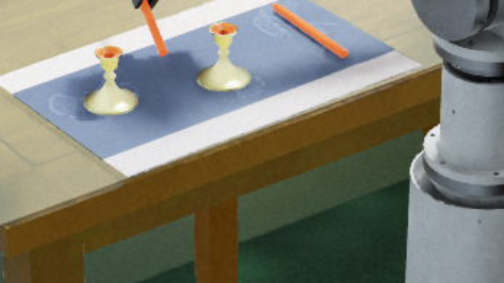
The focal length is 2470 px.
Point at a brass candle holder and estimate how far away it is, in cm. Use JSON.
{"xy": [98, 103], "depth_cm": 302.5}
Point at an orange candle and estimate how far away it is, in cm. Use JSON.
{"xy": [336, 50], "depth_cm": 311.8}
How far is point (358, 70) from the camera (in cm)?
308.9
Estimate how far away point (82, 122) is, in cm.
300.3
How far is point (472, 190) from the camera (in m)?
2.677
